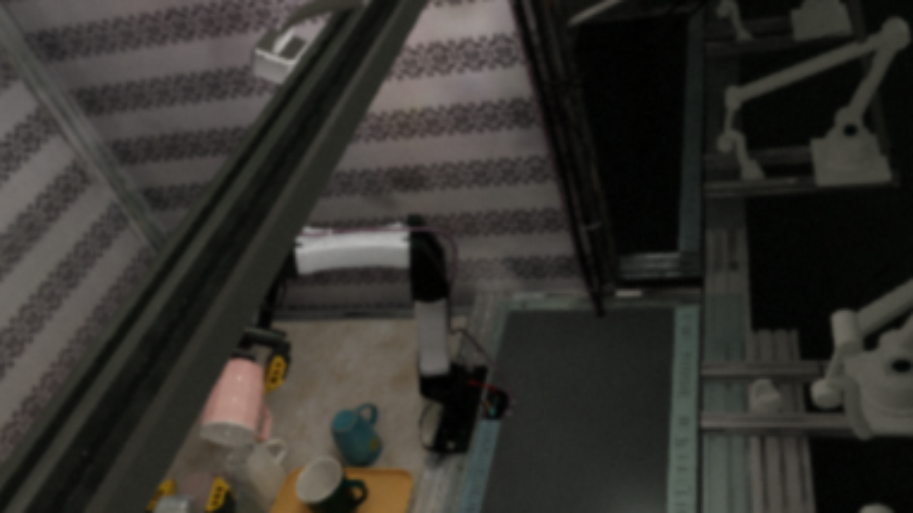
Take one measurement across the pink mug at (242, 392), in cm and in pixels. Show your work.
True span ≈ 13.1 cm
Endpoints: (230, 445), (251, 360)
Apparent span = √((251 − 230)² + (445 − 360)²) = 88 px
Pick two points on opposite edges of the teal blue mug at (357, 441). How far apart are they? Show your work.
True span ≈ 11.5 cm
Endpoints: (352, 408), (361, 467)
Apparent span = √((361 − 352)² + (467 − 408)²) = 60 px
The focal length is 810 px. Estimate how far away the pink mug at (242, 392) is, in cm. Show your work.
Distance = focal length × true span / apparent span = 810 × 13.1 / 88 = 120.6 cm
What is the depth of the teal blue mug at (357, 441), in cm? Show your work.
Distance = focal length × true span / apparent span = 810 × 11.5 / 60 = 155.2 cm
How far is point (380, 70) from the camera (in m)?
0.761
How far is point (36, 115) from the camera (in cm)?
161.6
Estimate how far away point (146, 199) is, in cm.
182.7
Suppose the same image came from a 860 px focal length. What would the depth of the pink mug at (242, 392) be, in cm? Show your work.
Distance = focal length × true span / apparent span = 860 × 13.1 / 88 = 128.0 cm
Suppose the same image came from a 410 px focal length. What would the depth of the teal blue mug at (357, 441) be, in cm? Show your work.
Distance = focal length × true span / apparent span = 410 × 11.5 / 60 = 78.6 cm
